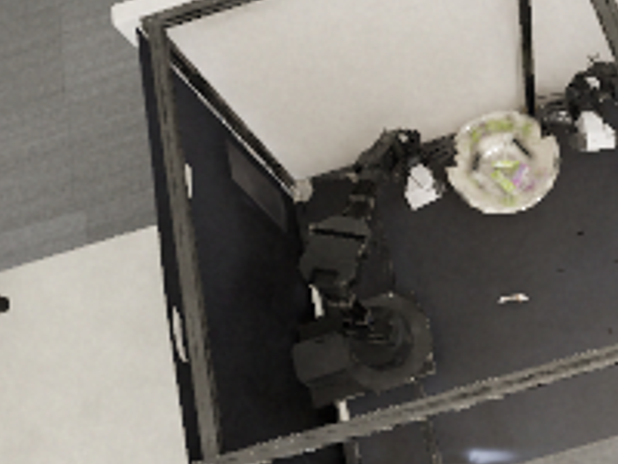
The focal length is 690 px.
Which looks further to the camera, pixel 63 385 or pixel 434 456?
pixel 63 385

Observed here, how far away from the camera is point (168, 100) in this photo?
3.477 feet

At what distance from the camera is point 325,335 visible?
1.49 metres

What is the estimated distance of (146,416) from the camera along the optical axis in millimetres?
1667

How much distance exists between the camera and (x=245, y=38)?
1240 mm

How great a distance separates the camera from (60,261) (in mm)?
1885

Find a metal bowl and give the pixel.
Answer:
(508, 137)

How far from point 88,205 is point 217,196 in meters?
1.68

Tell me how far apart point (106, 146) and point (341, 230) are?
1.98 m

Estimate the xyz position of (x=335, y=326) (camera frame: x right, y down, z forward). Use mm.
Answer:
(63, 208, 1540)

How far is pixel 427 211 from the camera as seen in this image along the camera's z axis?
1593 mm

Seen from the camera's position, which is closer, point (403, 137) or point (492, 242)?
point (403, 137)

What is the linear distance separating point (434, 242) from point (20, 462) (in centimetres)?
106.6

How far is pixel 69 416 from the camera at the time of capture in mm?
1731

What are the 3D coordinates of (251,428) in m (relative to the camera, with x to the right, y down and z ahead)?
(-0.092, 0.339, 1.234)

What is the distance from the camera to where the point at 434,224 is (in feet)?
5.18

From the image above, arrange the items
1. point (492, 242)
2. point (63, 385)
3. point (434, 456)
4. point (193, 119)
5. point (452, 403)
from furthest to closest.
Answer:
1. point (63, 385)
2. point (492, 242)
3. point (434, 456)
4. point (193, 119)
5. point (452, 403)

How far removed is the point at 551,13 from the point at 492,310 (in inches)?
24.87
